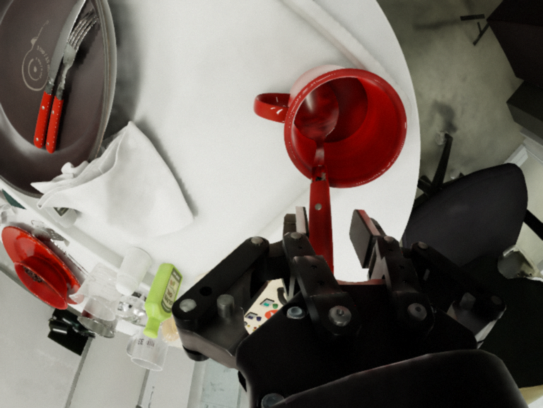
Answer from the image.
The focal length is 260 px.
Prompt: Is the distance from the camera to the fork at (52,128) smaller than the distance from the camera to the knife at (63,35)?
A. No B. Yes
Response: A

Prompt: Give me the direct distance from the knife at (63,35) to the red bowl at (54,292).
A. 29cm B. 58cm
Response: B

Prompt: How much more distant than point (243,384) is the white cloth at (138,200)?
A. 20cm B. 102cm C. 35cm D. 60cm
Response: A

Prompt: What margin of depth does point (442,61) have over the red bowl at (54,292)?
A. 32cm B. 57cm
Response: A

